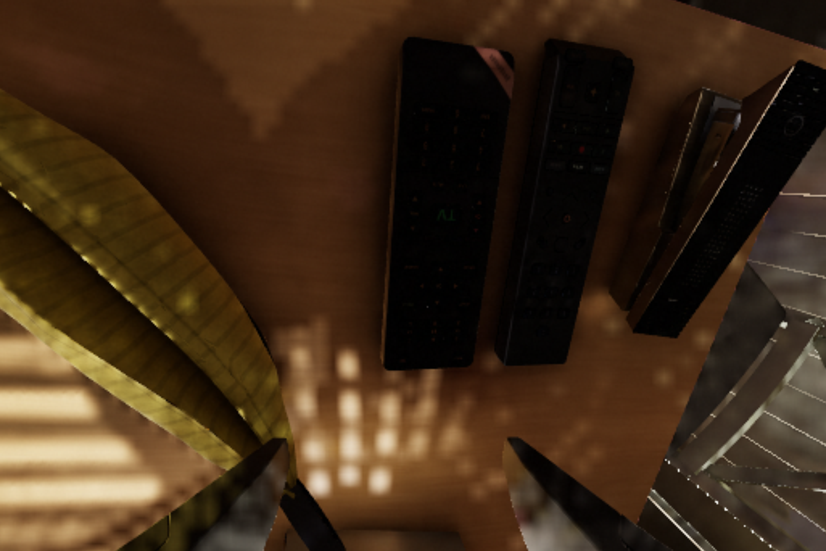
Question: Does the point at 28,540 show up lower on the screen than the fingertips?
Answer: yes

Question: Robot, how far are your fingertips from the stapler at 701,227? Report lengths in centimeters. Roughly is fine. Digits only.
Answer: 20

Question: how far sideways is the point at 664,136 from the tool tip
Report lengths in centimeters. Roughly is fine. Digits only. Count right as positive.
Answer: 16

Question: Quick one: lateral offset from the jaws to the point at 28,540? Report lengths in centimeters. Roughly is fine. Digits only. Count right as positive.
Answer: -22

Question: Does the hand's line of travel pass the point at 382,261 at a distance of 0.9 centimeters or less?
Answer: no

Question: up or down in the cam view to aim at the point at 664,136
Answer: up

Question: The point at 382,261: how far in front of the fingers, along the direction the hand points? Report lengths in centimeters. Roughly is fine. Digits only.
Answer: 12

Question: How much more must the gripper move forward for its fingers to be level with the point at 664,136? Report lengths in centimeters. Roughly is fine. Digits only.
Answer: 16

